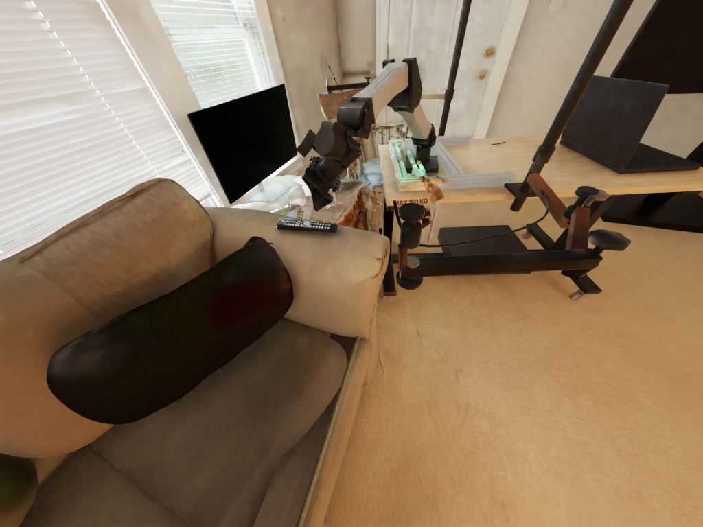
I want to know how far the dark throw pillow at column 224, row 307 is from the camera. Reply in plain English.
The z-distance from the camera to the dark throw pillow at column 224, row 307 is 21.3in.
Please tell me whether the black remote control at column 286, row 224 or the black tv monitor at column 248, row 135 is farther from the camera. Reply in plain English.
Ranking the black remote control at column 286, row 224 and the black tv monitor at column 248, row 135 by depth, the farther comes out as the black tv monitor.
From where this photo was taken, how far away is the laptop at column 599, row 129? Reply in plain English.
The distance between the lens and the laptop at column 599, row 129 is 33.2in.
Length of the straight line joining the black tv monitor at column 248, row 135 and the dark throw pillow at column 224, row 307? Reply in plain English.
The 3D distance between the black tv monitor at column 248, row 135 and the dark throw pillow at column 224, row 307 comes to 33.1in.
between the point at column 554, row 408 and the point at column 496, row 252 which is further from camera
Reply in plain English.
Between the point at column 554, row 408 and the point at column 496, row 252, the object deeper in the scene is the point at column 496, row 252.
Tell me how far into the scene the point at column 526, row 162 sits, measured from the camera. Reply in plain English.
In camera coordinates, the point at column 526, row 162 has a depth of 36.9in.
